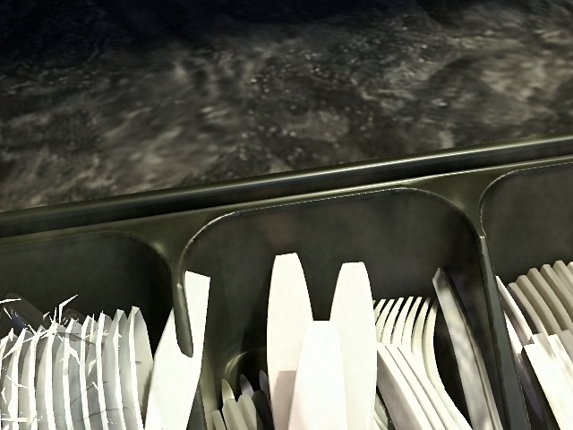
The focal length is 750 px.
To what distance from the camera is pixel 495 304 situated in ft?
0.723

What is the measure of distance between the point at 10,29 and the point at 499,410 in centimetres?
32.2

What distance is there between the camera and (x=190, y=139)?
347 mm

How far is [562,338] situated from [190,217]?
128 mm

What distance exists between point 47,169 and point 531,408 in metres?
0.225

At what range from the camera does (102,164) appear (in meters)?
0.338

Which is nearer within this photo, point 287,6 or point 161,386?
point 161,386

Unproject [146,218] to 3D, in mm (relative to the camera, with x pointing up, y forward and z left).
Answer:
(-1, 231, 43)

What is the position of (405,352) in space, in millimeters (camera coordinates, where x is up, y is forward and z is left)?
(-41, 222, -35)

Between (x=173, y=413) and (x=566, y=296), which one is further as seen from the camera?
(x=566, y=296)

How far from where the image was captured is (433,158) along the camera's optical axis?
9.26 inches

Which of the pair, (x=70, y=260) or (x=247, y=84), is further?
(x=247, y=84)

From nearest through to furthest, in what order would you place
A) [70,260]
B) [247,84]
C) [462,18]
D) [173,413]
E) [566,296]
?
[173,413]
[70,260]
[566,296]
[247,84]
[462,18]

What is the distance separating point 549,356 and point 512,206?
0.050m

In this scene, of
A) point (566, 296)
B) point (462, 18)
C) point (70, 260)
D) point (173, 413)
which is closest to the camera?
point (173, 413)

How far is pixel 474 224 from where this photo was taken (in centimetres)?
22.7

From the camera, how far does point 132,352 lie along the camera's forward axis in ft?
0.673

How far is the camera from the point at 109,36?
1.310 ft

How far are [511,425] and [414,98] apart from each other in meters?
0.188

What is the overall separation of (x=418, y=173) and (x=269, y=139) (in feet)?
0.397

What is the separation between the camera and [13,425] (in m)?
0.194

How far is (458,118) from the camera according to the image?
13.85 inches

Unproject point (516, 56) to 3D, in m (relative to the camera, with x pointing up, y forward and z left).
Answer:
(0.081, 0.381, -0.117)
